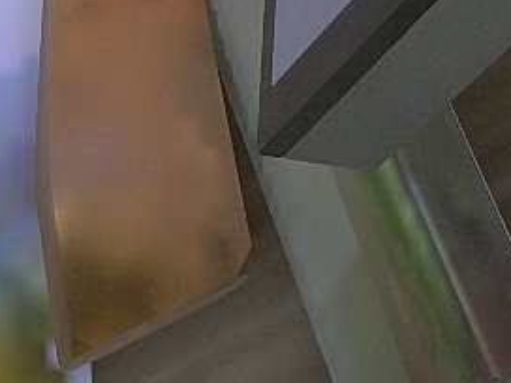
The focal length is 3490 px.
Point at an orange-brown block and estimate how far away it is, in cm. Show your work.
Position in the image: (102, 229)
Opposite edges: (37, 89), (215, 65)
Apparent span = sqrt((215 - 37)^2 + (89 - 65)^2) = 180 px
Actual span: about 4.2 cm
Distance = focal length * actual span / apparent span = 3490 * 4.2 / 180 = 81.4 cm
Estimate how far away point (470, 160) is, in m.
0.69
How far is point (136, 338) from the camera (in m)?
0.80
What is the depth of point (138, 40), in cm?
80.3
